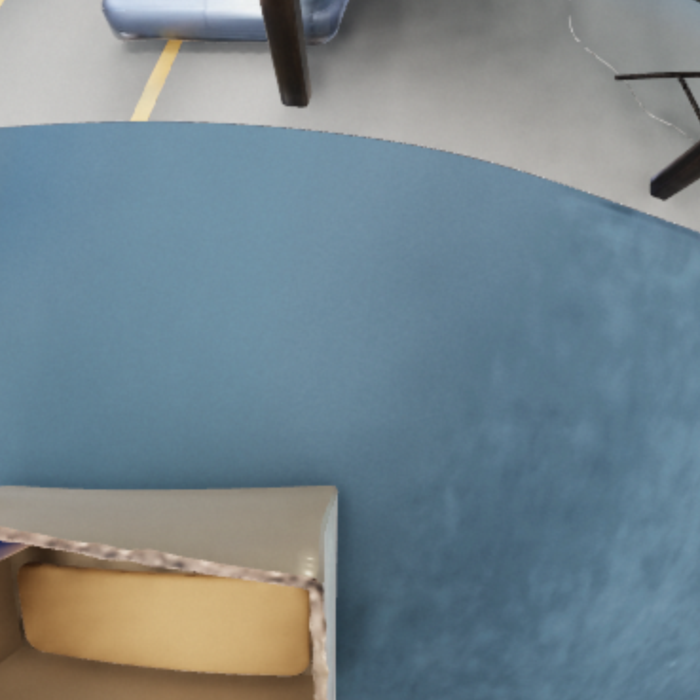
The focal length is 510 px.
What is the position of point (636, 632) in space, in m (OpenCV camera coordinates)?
(0.199, 0.189, 0.272)

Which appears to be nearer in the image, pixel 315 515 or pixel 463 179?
pixel 315 515

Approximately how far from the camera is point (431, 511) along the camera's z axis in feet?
0.92

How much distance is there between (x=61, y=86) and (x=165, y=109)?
36.7 cm

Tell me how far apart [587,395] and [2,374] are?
38.2cm

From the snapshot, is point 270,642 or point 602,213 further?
point 602,213

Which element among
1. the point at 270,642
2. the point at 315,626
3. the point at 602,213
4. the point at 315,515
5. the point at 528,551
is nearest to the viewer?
the point at 315,626

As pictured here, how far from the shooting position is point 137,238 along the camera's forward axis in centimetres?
29.9

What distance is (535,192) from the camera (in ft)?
1.00

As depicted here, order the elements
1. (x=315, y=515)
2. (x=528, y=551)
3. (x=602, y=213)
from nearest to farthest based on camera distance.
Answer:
(x=315, y=515), (x=528, y=551), (x=602, y=213)

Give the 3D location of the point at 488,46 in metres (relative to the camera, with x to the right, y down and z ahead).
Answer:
(0.357, -0.802, 1.141)

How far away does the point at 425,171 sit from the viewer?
1.001ft

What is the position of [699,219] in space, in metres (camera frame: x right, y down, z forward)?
(0.913, -0.368, 1.096)

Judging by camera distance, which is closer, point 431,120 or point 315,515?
point 315,515

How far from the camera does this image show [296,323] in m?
0.29

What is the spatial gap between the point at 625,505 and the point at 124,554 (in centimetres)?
29.1

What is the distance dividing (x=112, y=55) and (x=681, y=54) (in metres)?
1.66

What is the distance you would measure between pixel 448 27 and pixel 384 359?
4.062 feet

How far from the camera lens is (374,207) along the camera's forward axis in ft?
0.99

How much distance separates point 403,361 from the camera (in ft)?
0.96

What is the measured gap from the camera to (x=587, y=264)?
0.30 meters

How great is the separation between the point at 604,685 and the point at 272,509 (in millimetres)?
271

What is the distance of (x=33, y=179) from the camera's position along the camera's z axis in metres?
0.30
